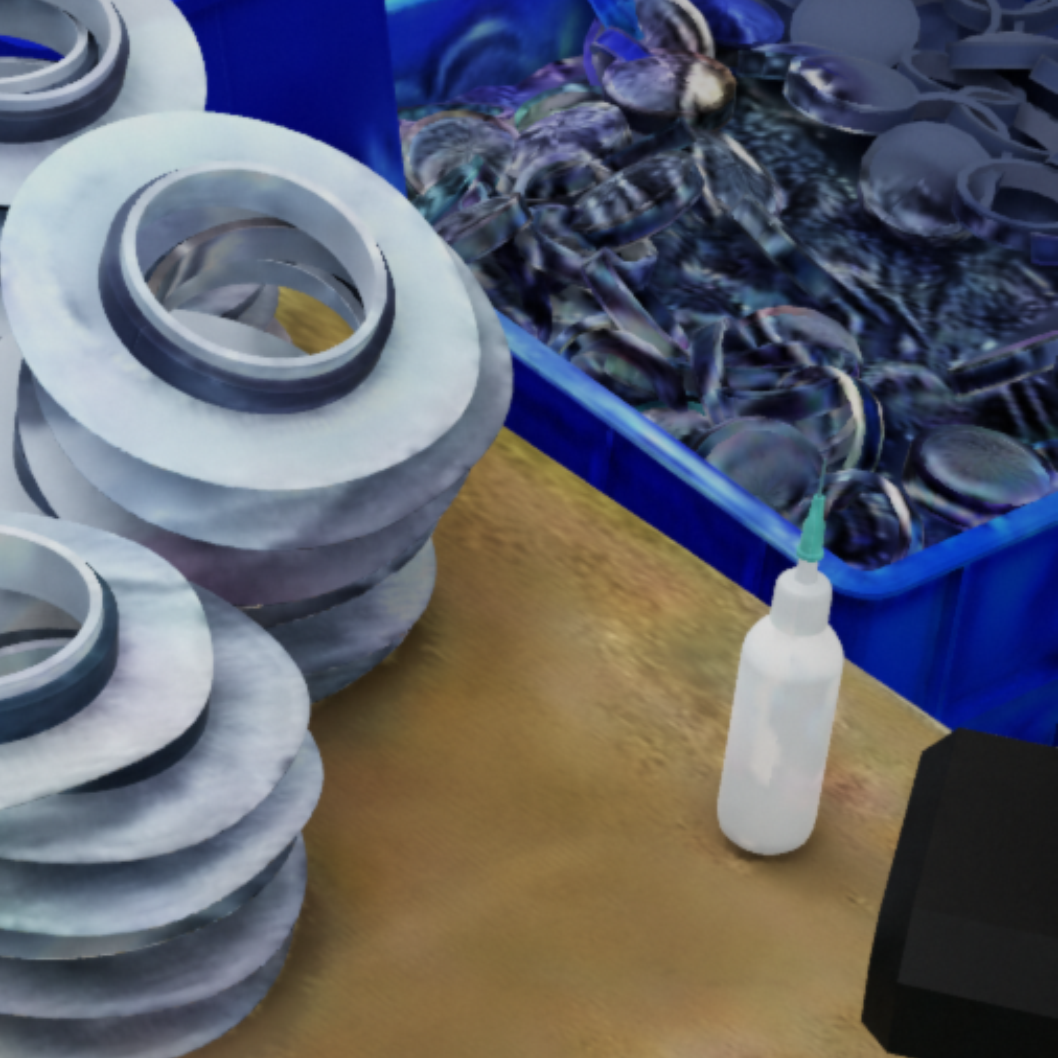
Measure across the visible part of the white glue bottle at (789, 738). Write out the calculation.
Real span ≈ 2.3 cm
Edge pixels: (730, 728), (827, 745)
Span in pixels = sqrt((827 - 730)^2 + (745 - 728)^2) = 98 px
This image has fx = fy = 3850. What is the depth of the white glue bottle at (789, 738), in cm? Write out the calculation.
Distance = focal length * real span / span in pixels = 3850 * 2.3 / 98 = 90.4 cm
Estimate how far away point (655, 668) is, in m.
0.963
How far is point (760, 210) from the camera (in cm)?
186.2
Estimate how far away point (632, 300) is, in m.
1.785
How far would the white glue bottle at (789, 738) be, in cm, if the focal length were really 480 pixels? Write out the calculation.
Distance = focal length * real span / span in pixels = 480 * 2.3 / 98 = 11.3 cm
